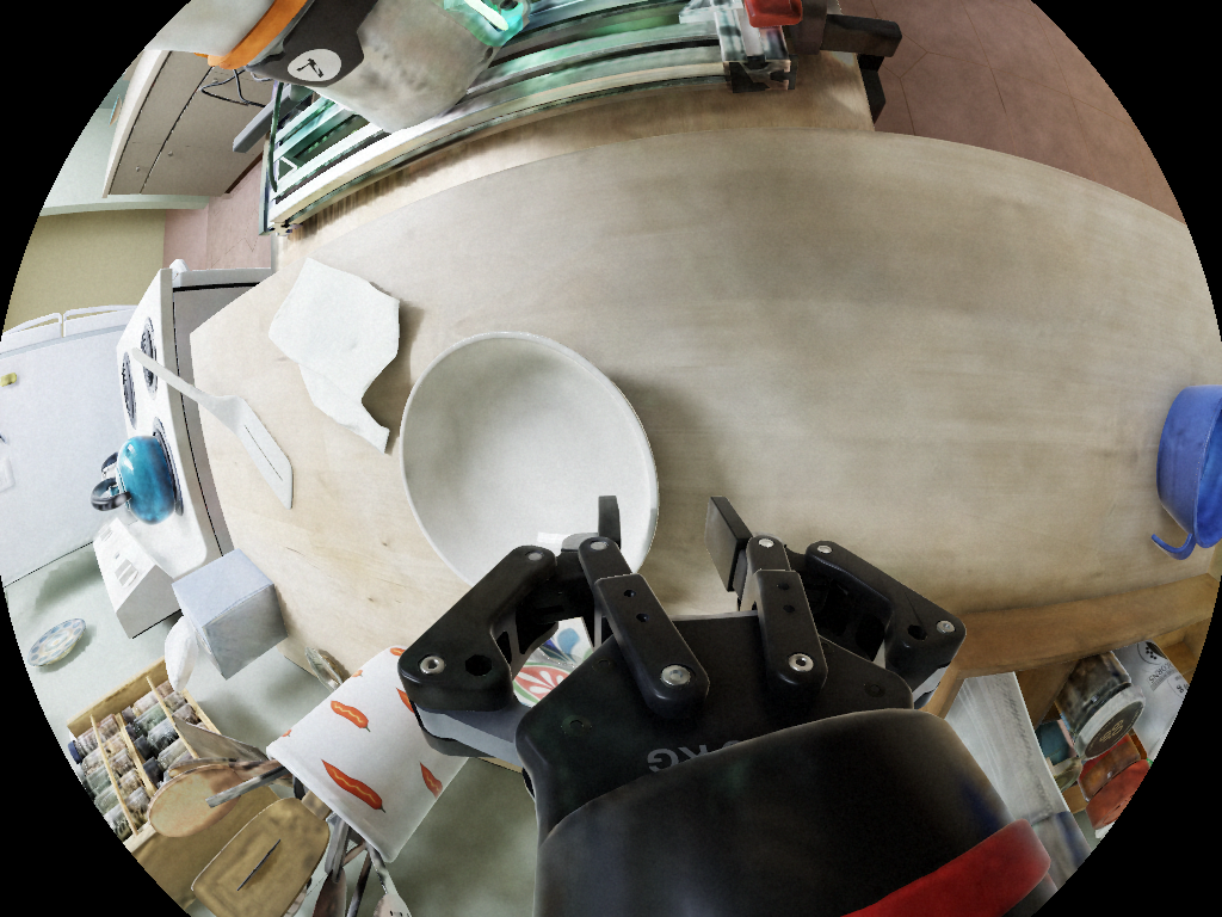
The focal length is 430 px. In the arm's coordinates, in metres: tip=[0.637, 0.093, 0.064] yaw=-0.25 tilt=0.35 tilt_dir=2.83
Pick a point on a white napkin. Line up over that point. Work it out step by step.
White napkin: at (319, 327)
Where the gripper would land: (683, 473)
Gap right in the image ≈ -0.264 m
Gap up in the image ≈ 0.085 m
Image right, in the arm's axes = (cos(yaw), sin(yaw)) = (cos(-0.25), sin(-0.25)) = (0.969, -0.247)
Image up, in the arm's axes = (-sin(yaw), cos(yaw)) = (0.247, 0.969)
Move = gap right × image right + gap up × image up = -0.264 × (0.969, -0.247) + 0.085 × (0.247, 0.969) = (-0.235, 0.148) m
Target = tip + move = (0.637, 0.093) + (-0.235, 0.148) = (0.402, 0.241) m
Distance to move = √((-0.235)² + 0.148²) = 0.278 m
Already lined up (within 0.02 m)? 0.278 ≥ 0.02, so no
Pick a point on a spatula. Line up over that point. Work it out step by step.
Spatula: at (264, 442)
Where the gripper would land: (683, 473)
Gap right in the image ≈ -0.424 m
Gap up in the image ≈ -0.022 m, ignoring height (the point only appears above the landing spot because of the viewpoint)
Image right, in the arm's axes = (cos(yaw), sin(yaw)) = (cos(-0.25), sin(-0.25)) = (0.969, -0.247)
Image up, in the arm's axes = (-sin(yaw), cos(yaw)) = (0.247, 0.969)
Move = gap right × image right + gap up × image up = -0.424 × (0.969, -0.247) + (-0.022) × (0.247, 0.969) = (-0.416, 0.083) m
Target = tip + move = (0.637, 0.093) + (-0.416, 0.083) = (0.221, 0.176) m
Distance to move = √((-0.416)² + 0.083²) = 0.424 m
Already lined up (within 0.02 m)? 0.424 ≥ 0.02, so no
